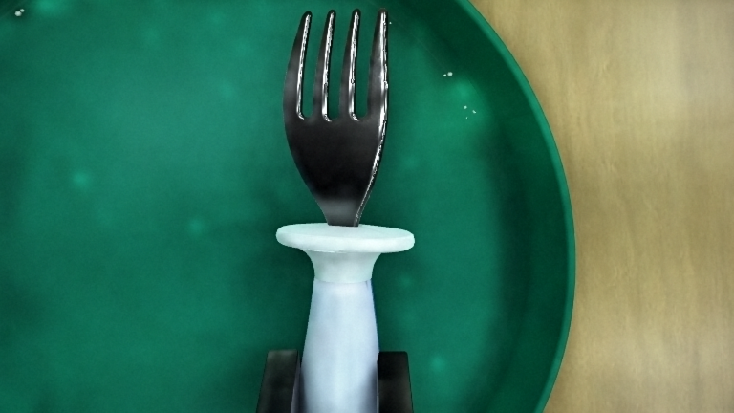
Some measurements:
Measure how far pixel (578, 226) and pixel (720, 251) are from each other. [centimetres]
4.1 centimetres

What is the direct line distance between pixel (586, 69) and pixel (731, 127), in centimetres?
4.3 centimetres

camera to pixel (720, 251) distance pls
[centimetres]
17.7 centimetres

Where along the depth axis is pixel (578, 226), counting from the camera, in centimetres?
17.5 centimetres

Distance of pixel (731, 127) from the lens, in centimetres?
17.1 centimetres

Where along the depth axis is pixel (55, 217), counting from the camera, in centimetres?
16.6 centimetres

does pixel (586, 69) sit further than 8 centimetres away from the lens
yep

